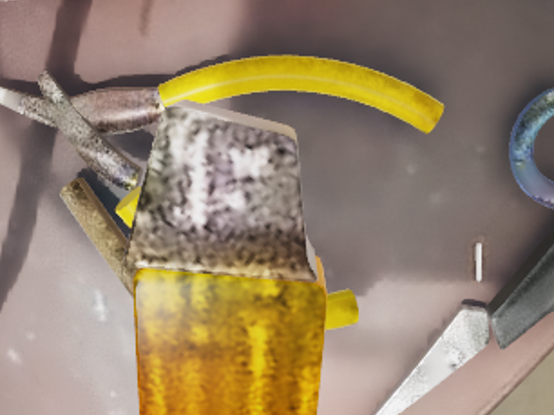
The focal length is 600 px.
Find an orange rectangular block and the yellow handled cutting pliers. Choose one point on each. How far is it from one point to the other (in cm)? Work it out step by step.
Orange rectangular block: at (241, 278), depth ≈ 7.0 cm
Yellow handled cutting pliers: at (100, 111), depth ≈ 14.6 cm
Gap in the image plane ≈ 4.8 cm
Depth gap = 14.6 - 7.0 = 7.6 cm
Total distance = sqrt(gap in the image plane^2 + depth gap^2) = sqrt(4.8^2 + 7.6^2) = 9.0 cm
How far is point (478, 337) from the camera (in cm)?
15.3
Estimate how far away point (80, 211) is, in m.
0.155
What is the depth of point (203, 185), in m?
0.067
